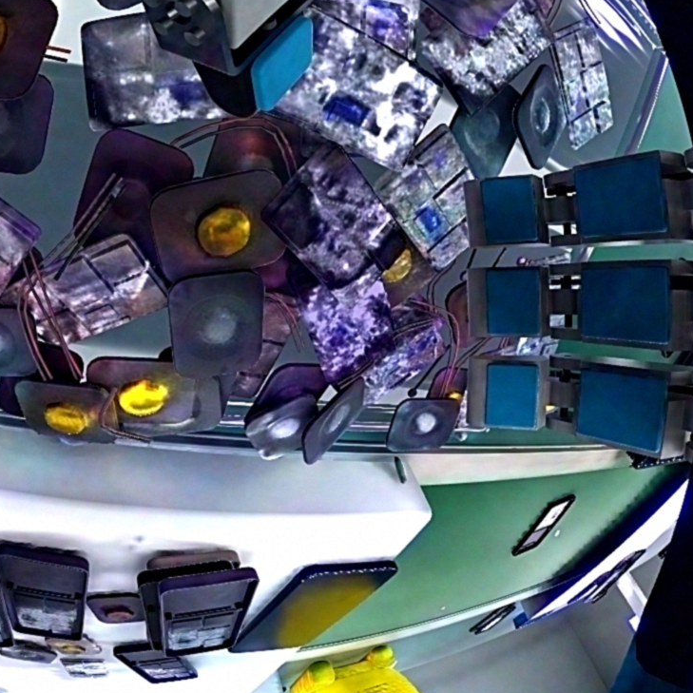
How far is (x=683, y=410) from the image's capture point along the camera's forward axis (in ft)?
0.36

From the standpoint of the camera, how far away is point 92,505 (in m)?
0.18

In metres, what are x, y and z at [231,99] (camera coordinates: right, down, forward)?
(-0.027, -0.061, 0.097)

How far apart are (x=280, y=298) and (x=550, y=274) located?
0.354 feet

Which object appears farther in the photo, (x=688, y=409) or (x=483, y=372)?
(x=483, y=372)

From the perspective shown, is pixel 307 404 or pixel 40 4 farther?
pixel 307 404

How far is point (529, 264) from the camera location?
9.14 inches

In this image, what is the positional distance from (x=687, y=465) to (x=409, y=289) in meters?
1.03

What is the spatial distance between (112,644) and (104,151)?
14.14 inches

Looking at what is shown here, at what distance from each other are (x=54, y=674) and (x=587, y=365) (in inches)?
20.06

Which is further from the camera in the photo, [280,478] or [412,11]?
[280,478]

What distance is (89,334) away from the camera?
168mm

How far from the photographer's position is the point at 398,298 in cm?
22.2

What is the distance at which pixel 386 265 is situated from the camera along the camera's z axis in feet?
0.65

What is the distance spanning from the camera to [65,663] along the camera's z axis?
0.892ft

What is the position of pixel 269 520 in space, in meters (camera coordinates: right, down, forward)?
(-0.039, 0.092, 0.223)

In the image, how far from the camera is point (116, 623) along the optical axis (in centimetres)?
24.1
